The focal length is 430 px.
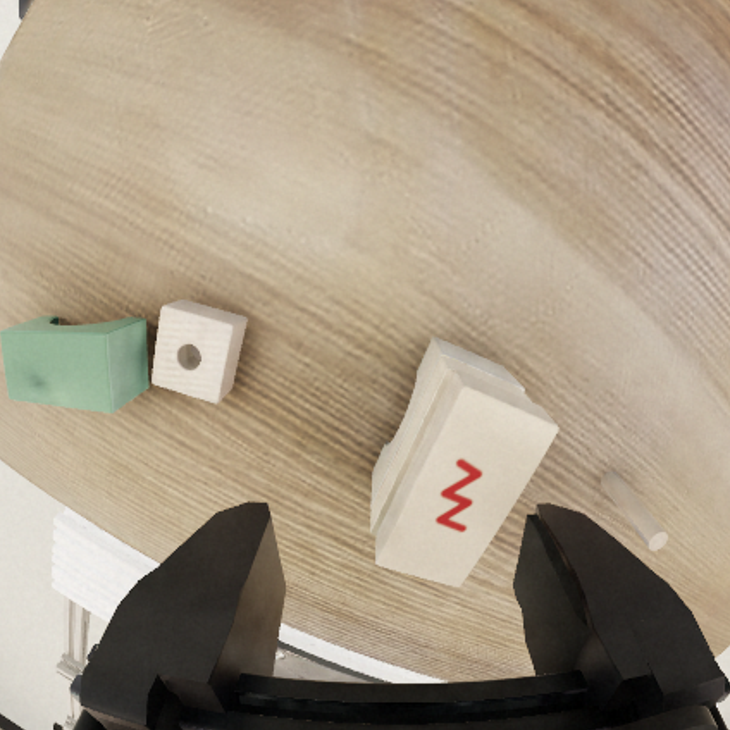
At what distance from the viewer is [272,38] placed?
0.130 metres

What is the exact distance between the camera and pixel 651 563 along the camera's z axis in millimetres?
183

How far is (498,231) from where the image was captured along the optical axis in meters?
0.146

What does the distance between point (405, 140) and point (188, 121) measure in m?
0.082

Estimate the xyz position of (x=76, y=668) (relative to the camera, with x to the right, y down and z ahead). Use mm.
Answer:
(-300, 281, 281)

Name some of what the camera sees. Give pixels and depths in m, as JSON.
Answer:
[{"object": "green arch block", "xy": [59, 379], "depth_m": 0.137}, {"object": "wooden stick", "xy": [651, 527], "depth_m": 0.127}, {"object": "square wooden block", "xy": [205, 365], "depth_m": 0.147}]

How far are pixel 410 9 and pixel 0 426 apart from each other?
0.275 m

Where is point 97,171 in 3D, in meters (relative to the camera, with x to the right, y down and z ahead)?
(-0.111, -0.085, 0.145)

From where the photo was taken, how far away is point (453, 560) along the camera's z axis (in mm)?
114

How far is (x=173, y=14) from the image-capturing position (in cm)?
12.6

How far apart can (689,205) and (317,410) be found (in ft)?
0.584

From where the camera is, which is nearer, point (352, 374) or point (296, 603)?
point (352, 374)

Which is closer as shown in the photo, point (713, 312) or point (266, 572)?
point (266, 572)

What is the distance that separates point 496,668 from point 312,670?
11.9cm

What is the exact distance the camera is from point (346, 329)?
159 mm

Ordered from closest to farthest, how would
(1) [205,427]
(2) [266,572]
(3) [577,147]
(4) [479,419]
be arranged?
1. (2) [266,572]
2. (4) [479,419]
3. (3) [577,147]
4. (1) [205,427]

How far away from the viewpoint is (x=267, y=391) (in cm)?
16.7

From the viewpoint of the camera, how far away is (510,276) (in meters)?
0.150
